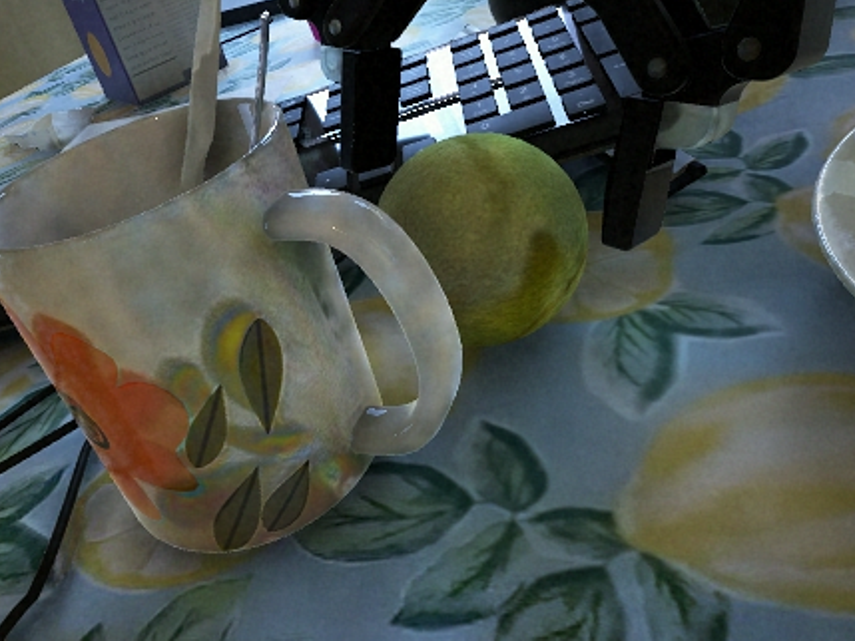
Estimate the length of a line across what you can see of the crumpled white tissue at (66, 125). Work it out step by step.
Physical size ≈ 7.3 cm
Edge pixels: (20, 147), (95, 112)
Size in pixels = √((95 − 20)² + (147 − 112)²) = 83 px
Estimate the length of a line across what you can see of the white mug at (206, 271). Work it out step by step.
Physical size ≈ 12.4 cm
Edge pixels: (115, 127), (347, 493)
Size in pixels = √((347 − 115)² + (493 − 127)²) = 433 px
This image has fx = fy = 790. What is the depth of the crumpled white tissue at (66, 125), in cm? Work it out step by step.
Distance from the camera = focal length × physical size ÷ size in pixels = 790 × 7.3 ÷ 83 = 69.5 cm
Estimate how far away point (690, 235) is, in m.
0.273
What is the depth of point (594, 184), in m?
0.325
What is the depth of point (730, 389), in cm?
20.8
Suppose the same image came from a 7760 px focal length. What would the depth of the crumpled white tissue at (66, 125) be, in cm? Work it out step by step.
Distance from the camera = focal length × physical size ÷ size in pixels = 7760 × 7.3 ÷ 83 = 682.5 cm
